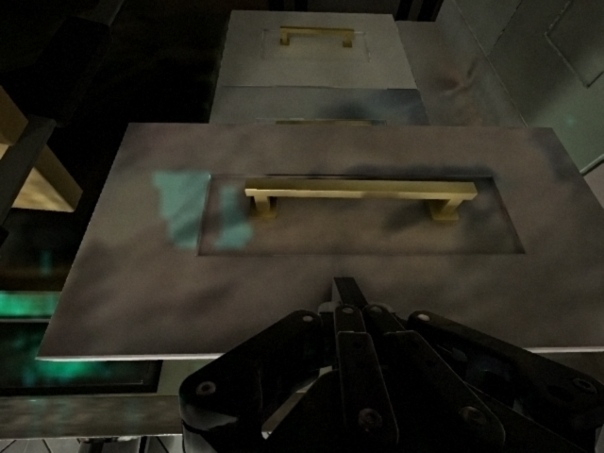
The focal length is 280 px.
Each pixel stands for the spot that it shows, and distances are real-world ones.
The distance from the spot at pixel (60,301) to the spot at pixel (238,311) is 10.5 cm.
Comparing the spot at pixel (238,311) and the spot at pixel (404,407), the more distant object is the spot at pixel (238,311).
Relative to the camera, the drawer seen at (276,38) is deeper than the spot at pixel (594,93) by 29.1 cm.
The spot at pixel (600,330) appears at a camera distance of 16.7 cm.
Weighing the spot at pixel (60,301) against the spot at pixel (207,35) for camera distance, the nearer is the spot at pixel (60,301).
